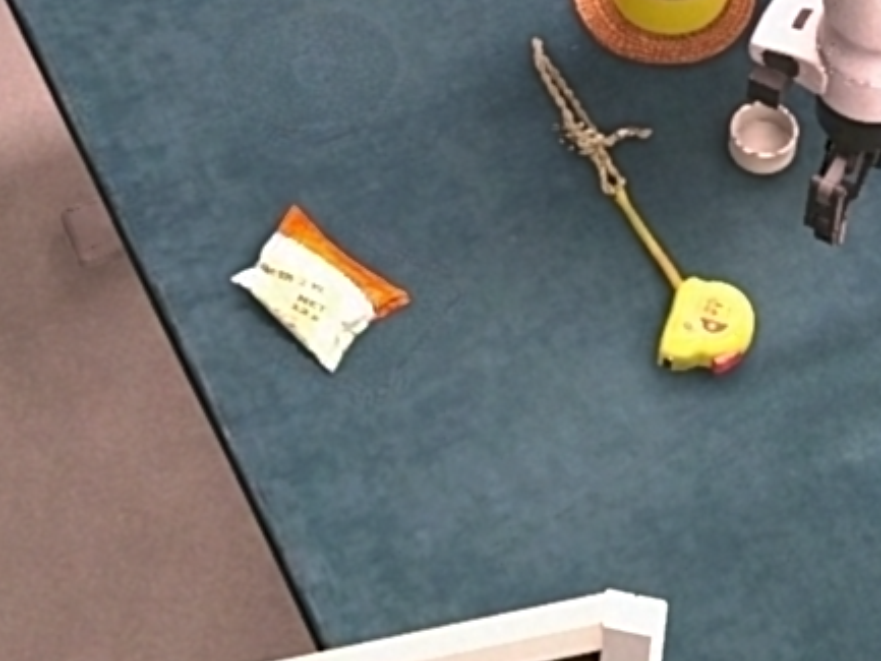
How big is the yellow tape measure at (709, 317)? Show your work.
Actual size ~ 6.9 cm
Edges: (700, 365), (717, 282)
Size in the image = sqrt((717 - 700)**2 + (365 - 282)**2) = 85 px
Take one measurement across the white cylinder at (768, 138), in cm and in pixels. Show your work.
Actual size ~ 5.4 cm
Edges: (730, 133), (795, 142)
Size in the image = sqrt((795 - 730)**2 + (142 - 133)**2) = 66 px
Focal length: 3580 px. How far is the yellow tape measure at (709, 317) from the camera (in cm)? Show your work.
Depth = focal length * actual size / size in the image = 3580 * 6.9 / 85 = 290.6 cm
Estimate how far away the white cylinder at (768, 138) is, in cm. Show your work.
Depth = focal length * actual size / size in the image = 3580 * 5.4 / 66 = 292.9 cm
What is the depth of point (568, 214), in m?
2.931
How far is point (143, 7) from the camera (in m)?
3.028
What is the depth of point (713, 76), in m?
3.011
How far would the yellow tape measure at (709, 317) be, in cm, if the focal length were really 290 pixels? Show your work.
Depth = focal length * actual size / size in the image = 290 * 6.9 / 85 = 23.5 cm
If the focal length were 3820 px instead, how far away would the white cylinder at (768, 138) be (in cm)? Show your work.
Depth = focal length * actual size / size in the image = 3820 * 5.4 / 66 = 312.5 cm
